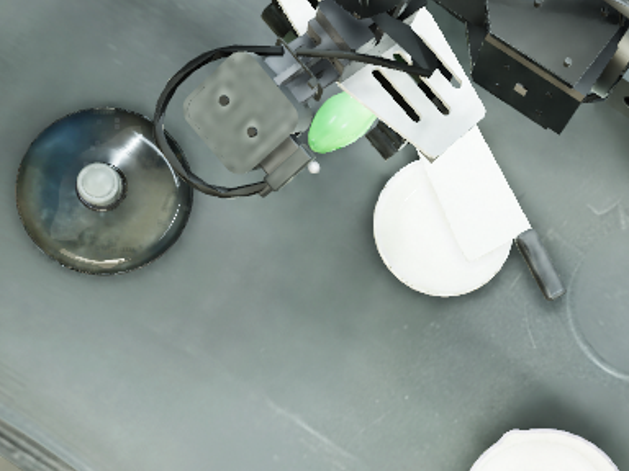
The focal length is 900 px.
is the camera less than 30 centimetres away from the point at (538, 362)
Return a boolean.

False

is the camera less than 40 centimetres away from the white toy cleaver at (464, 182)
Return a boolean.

False

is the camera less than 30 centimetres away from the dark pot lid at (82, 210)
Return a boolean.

False

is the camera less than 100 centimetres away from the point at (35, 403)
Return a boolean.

True

